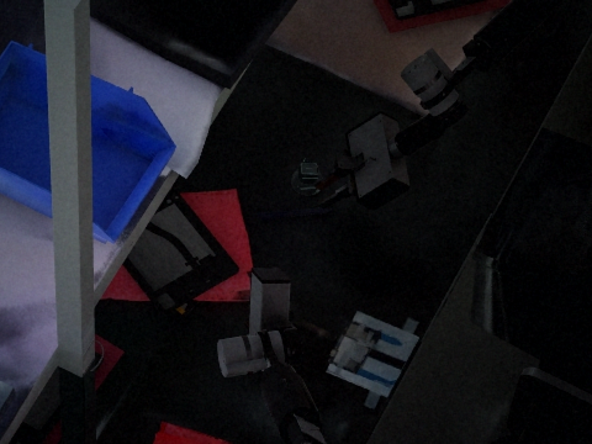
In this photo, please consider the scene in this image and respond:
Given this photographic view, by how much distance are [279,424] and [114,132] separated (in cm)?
62.8

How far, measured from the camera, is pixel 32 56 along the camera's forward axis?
3974mm

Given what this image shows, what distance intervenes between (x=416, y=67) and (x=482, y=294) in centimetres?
61.4

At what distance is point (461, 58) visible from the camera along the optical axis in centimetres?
471.0

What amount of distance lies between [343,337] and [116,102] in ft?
2.218

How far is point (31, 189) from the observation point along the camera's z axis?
386.7 centimetres

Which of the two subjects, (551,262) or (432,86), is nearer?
(432,86)

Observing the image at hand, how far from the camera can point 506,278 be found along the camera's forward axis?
466.9cm

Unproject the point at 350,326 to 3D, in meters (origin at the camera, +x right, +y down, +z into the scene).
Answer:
(0.092, 0.175, 4.416)

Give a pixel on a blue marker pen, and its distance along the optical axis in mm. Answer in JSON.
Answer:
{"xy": [264, 217], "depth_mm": 4519}

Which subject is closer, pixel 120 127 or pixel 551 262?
pixel 120 127

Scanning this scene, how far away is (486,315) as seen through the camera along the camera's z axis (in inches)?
188.87

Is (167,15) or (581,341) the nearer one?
(581,341)

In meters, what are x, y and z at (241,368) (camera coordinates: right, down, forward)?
(-0.079, 0.210, 3.771)

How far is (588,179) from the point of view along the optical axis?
4.762 metres

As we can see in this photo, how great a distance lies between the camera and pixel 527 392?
3.888m

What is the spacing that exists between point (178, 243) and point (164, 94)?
0.441m

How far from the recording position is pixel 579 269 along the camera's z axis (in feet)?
15.337

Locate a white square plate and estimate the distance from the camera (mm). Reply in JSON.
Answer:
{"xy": [358, 345], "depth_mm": 4396}
